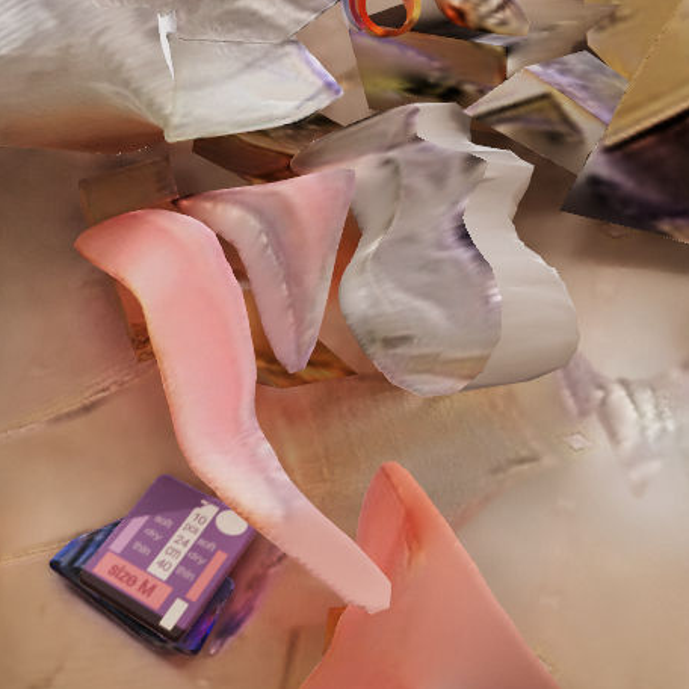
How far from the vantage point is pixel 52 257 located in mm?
4698

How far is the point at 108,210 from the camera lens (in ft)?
15.255

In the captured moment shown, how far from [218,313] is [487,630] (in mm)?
533

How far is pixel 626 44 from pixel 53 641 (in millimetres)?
1122

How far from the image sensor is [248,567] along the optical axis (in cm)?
452.1

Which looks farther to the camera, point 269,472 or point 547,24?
point 547,24

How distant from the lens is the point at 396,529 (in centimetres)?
442.8

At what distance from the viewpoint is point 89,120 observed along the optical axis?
15.123ft

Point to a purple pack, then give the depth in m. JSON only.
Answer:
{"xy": [166, 591], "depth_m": 4.469}

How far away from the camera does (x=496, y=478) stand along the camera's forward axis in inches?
180.71

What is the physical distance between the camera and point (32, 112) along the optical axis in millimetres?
4546

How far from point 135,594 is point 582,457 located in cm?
62.8

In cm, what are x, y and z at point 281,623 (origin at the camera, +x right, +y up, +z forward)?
(-8.1, -36.2, 449.0)

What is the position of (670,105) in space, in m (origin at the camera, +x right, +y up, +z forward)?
(0.440, 0.324, 4.684)

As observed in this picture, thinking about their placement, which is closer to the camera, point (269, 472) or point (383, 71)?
point (269, 472)

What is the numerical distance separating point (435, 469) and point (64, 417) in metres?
0.498

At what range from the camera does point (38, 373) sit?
4.624 m
